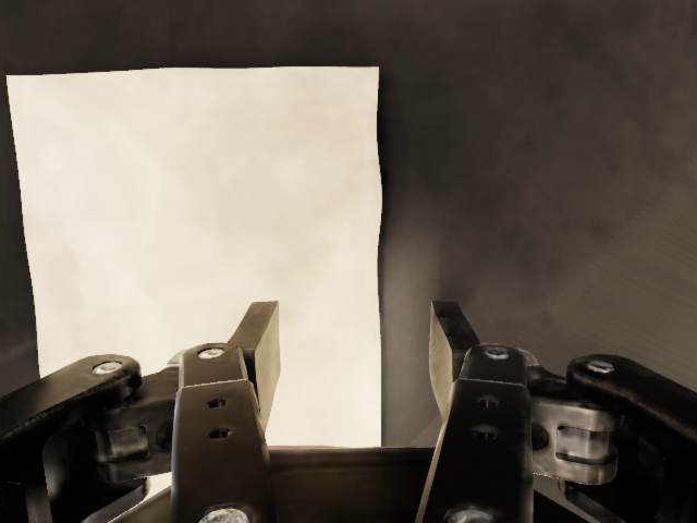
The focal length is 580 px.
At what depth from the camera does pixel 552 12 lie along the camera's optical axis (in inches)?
6.35

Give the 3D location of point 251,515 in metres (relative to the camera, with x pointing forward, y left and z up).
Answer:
(0.061, 0.010, -0.027)

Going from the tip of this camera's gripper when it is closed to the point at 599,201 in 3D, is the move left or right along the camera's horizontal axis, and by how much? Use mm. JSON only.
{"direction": "right", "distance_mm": 74}

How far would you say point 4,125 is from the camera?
0.170m

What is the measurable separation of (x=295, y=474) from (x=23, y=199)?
13.7cm

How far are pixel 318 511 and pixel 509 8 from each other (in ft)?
0.474

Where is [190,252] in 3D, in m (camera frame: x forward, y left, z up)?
(0.175, 0.048, 0.003)

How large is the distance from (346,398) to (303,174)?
71mm

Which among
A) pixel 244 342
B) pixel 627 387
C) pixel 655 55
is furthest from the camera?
pixel 655 55

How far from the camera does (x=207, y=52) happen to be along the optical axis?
165mm

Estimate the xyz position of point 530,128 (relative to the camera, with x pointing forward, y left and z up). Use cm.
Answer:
(16.8, -5.3, 3.9)

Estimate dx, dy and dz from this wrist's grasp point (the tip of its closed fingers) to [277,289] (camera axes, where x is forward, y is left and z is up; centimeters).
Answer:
(1.6, 2.3, 1.2)

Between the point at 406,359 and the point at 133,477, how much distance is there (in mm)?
95

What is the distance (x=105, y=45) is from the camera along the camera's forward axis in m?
0.165

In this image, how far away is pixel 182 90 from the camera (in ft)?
0.538

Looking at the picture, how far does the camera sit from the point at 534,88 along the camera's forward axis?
16.6 centimetres

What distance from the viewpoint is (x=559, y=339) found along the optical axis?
0.181 meters

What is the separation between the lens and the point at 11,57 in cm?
16.6

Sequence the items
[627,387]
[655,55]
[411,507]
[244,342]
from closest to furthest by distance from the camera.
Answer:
[411,507]
[627,387]
[244,342]
[655,55]

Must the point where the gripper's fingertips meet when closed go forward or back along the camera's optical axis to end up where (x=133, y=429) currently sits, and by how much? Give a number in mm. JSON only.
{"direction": "back", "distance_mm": 52}

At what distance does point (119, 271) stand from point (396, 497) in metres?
0.131

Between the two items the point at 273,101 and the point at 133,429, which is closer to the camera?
the point at 133,429

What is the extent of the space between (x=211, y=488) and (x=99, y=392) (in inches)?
1.80

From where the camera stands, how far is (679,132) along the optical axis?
16.8cm

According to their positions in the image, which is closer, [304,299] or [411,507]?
[411,507]

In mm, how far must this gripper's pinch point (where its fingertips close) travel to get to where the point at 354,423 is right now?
39

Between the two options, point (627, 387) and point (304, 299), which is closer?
point (627, 387)
